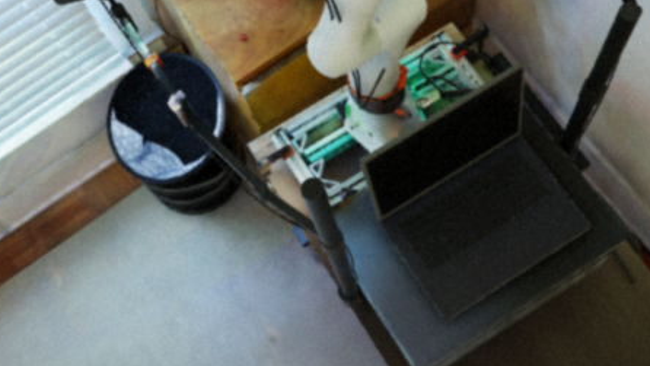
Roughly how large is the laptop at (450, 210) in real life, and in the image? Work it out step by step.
Actual size ≈ 35.2 cm
Endpoints: (393, 246), (538, 157)
Size in the image = √((538 - 393)² + (246 - 157)²) = 170 px
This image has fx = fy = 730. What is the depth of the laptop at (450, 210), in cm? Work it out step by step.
Depth = focal length · actual size / size in the image = 730 · 35.2 / 170 = 151.2 cm
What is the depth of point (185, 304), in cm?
241.8
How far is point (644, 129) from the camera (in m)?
2.009
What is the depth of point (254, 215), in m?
2.496
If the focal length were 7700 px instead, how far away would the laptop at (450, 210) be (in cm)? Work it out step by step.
Depth = focal length · actual size / size in the image = 7700 · 35.2 / 170 = 1594.4 cm
